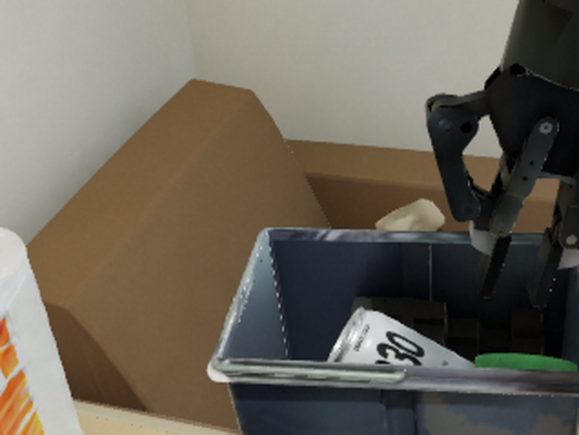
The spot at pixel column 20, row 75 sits 1.27 m from the camera.
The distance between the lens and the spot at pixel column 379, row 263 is 0.69 m.
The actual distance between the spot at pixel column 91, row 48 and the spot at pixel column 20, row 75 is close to 0.17 m.
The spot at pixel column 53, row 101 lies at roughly 1.34 m from the camera.
